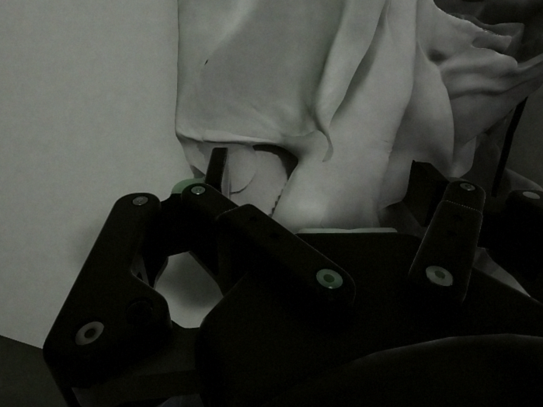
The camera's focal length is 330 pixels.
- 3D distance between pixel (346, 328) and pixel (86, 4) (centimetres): 21.1
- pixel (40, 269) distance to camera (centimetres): 28.1
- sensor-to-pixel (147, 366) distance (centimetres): 7.0
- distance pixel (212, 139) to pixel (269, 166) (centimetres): 3.0
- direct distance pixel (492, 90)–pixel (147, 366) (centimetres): 14.8
